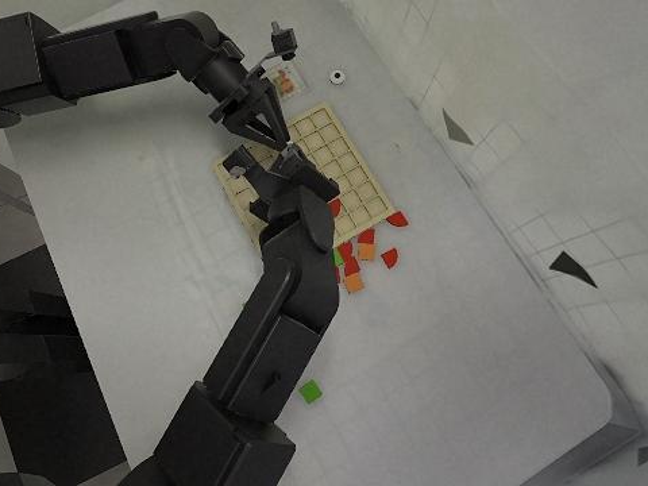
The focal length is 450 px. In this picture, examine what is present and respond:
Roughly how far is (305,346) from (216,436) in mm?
118

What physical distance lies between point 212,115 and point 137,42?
127 millimetres

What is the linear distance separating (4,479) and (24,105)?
1.546ft

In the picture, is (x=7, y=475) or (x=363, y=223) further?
(x=363, y=223)

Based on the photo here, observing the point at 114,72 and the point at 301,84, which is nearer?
the point at 114,72

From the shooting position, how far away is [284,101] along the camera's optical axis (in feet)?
2.433

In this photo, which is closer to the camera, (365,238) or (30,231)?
(365,238)

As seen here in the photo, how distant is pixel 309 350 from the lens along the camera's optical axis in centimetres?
45.9

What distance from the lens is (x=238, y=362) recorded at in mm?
422

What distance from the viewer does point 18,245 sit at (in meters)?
1.403

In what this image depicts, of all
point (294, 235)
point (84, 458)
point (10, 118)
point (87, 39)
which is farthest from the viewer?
point (84, 458)

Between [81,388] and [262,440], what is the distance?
0.903 metres

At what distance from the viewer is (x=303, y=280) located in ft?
1.438

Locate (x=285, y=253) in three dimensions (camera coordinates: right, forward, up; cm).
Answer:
(-4.1, 47.5, -1.1)

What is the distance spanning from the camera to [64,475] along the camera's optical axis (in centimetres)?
104.5

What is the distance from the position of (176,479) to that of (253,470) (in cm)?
7.3

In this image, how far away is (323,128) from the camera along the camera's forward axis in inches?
28.84

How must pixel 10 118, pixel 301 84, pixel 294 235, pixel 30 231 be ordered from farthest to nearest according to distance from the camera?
pixel 30 231 → pixel 301 84 → pixel 10 118 → pixel 294 235

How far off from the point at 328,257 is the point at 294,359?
11.7 cm

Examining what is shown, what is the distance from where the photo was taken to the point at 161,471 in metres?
0.433

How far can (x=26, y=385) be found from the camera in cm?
108.4

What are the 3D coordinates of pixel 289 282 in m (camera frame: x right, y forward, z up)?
(-0.034, 0.435, -0.038)

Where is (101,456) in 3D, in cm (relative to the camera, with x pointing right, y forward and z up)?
(-54.1, 105.9, -52.2)
